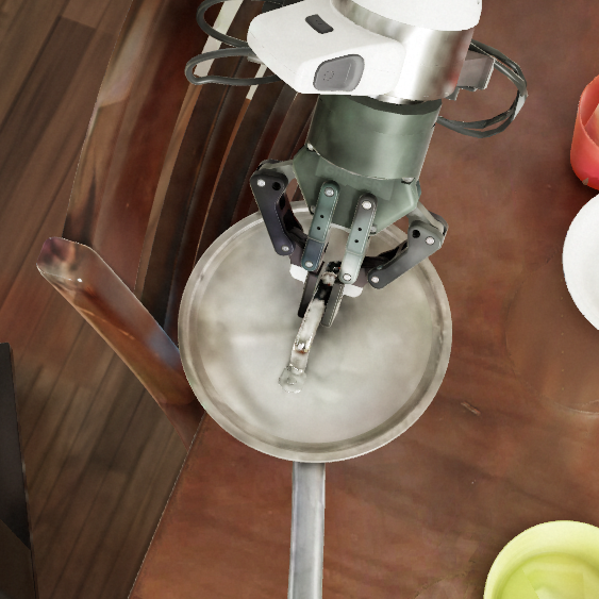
pixel x=134, y=109 distance from the silver pot seen at x=305, y=534: 305 millimetres.
depth reading for the silver pot seen at x=305, y=534: 902 millimetres.
depth of pixel x=188, y=78: 888 millimetres.
closer: pixel x=85, y=438 or pixel x=134, y=109: Pixel x=134, y=109.
which nearer pixel x=454, y=554 vs pixel x=305, y=147: Pixel x=305, y=147.
distance from camera to pixel x=246, y=394: 938 millimetres.
